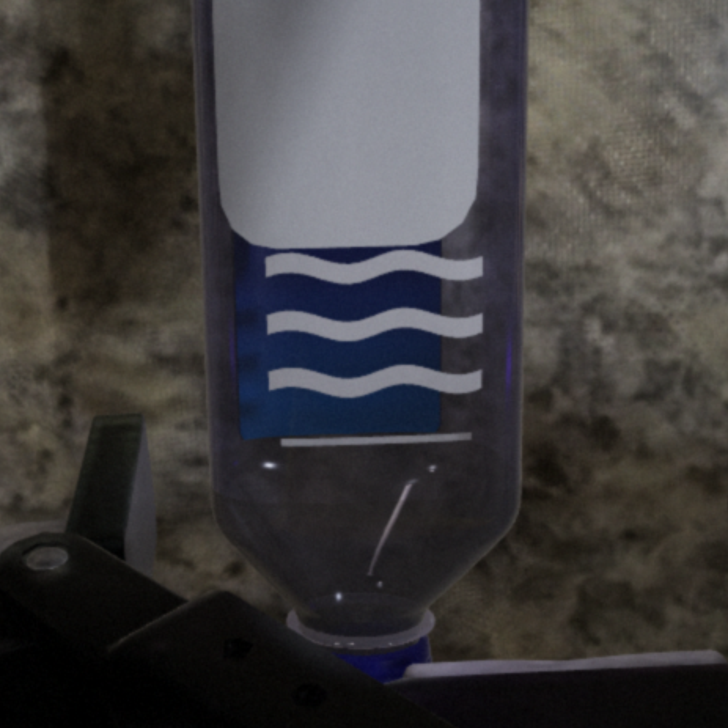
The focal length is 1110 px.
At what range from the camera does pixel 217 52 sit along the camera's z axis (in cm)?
19.4

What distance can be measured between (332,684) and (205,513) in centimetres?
17.7

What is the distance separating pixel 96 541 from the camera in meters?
0.12

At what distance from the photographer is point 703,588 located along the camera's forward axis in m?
0.28

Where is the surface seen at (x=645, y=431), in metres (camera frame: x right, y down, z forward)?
(0.067, 0.016, 0.271)

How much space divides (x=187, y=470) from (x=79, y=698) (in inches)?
5.79

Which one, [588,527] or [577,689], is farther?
[588,527]

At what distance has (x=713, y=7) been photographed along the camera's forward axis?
26.0 cm

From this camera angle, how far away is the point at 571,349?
0.27 m

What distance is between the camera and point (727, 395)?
0.27 meters

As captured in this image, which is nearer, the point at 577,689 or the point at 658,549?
the point at 577,689

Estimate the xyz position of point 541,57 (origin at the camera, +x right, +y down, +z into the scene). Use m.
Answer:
(0.039, -0.068, 0.257)

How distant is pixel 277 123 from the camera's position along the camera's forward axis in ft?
0.63

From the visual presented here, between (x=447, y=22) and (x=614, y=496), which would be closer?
(x=447, y=22)

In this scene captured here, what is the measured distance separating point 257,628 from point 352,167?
0.11 meters

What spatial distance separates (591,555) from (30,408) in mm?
139

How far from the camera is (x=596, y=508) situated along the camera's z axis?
27.2cm
